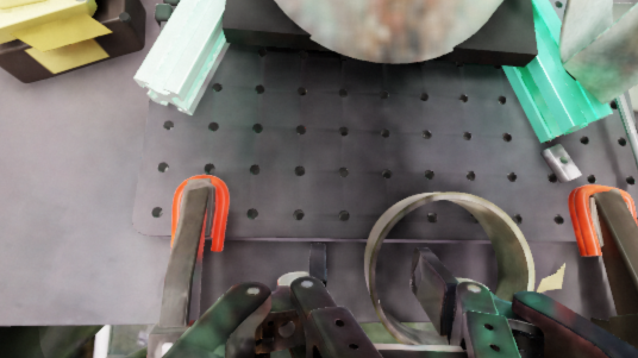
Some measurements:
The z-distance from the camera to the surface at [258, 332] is 4.4 inches.
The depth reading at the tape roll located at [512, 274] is 7.0 inches.
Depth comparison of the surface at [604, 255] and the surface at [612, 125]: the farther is the surface at [612, 125].
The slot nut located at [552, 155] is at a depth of 7.9 inches.
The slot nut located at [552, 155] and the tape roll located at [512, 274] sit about 3.1 inches from each other.
